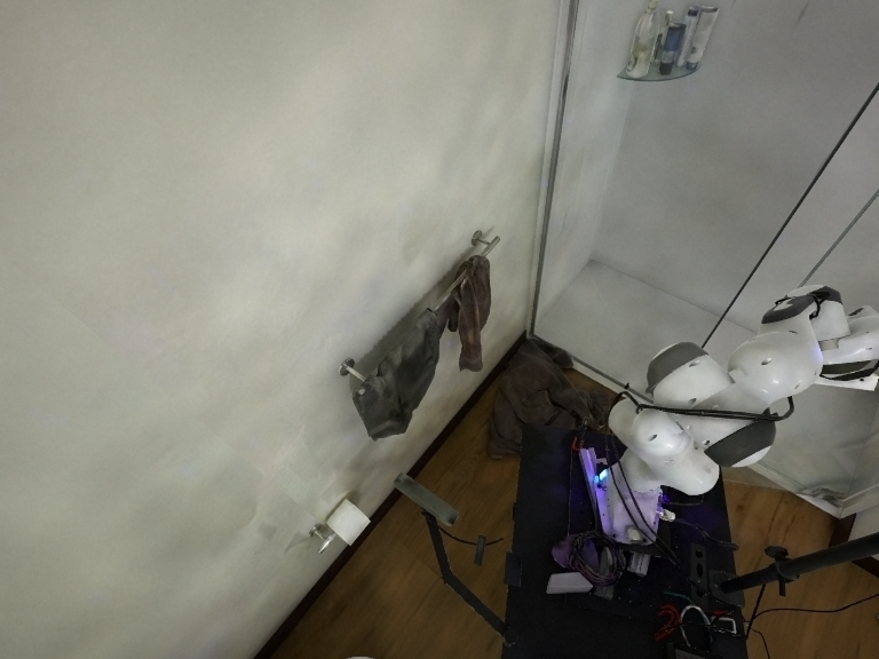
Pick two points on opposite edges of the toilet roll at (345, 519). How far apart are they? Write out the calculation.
Physical span ≈ 11.8 cm
Edge pixels: (335, 510), (360, 533)
Span in the image = √((360 − 335)² + (533 − 510)²) = 34 px
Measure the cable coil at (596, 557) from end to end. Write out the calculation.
Physical span ≈ 12.1 cm
Edge pixels: (586, 578), (607, 536)
Span in the image = √((607 − 586)² + (578 − 536)²) = 47 px
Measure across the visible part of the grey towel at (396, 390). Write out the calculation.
Physical span ≈ 33.3 cm
Edge pixels: (365, 427), (439, 342)
Span in the image = √((439 − 365)² + (427 − 342)²) = 113 px
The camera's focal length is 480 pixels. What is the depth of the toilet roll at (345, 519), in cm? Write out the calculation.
Depth = focal length × physical span ÷ span in the image = 480 × 11.8 ÷ 34 = 166.6 cm
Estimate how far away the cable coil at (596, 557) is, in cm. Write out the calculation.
Depth = focal length × physical span ÷ span in the image = 480 × 12.1 ÷ 47 = 123.6 cm
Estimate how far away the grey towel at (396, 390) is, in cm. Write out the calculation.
Depth = focal length × physical span ÷ span in the image = 480 × 33.3 ÷ 113 = 141.5 cm
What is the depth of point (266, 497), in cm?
129.9
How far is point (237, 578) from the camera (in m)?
1.39
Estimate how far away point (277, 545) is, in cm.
148.5
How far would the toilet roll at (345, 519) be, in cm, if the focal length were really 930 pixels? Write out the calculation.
Depth = focal length × physical span ÷ span in the image = 930 × 11.8 ÷ 34 = 322.8 cm
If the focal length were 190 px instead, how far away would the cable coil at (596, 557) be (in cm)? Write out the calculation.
Depth = focal length × physical span ÷ span in the image = 190 × 12.1 ÷ 47 = 48.9 cm
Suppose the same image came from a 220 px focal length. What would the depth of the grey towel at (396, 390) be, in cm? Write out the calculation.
Depth = focal length × physical span ÷ span in the image = 220 × 33.3 ÷ 113 = 64.8 cm
